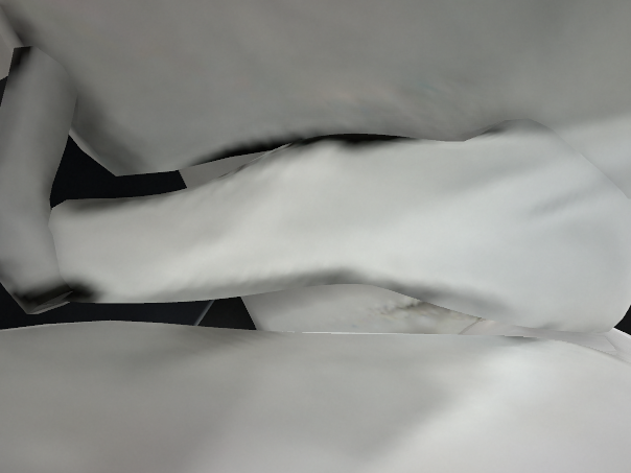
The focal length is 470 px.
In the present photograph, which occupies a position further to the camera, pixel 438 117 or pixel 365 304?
pixel 365 304

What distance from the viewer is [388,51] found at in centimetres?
6.3

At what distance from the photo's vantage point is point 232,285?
0.202 feet

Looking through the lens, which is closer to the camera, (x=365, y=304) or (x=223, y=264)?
(x=223, y=264)

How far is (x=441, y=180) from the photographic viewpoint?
2.41 inches

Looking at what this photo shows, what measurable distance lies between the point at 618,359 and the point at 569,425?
0.054 feet

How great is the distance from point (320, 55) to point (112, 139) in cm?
3.7

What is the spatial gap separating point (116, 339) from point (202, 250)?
0.090ft

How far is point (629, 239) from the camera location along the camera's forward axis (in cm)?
7.3

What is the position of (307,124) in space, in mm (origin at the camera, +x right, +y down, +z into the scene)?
(-1, -18, 77)

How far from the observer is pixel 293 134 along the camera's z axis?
7.9 cm

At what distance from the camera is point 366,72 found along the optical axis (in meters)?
0.068

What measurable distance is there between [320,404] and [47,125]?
0.190 feet

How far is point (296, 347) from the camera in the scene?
8.0 cm

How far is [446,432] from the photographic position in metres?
0.066

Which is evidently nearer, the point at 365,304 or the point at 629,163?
the point at 629,163

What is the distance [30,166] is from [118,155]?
1.5 cm

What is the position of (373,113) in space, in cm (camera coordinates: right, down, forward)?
(0.9, -1.9, 7.3)

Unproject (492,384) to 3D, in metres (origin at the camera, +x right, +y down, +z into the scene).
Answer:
(0.027, 0.022, 0.069)

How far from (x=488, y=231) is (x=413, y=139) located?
0.016 m

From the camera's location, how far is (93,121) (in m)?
0.078
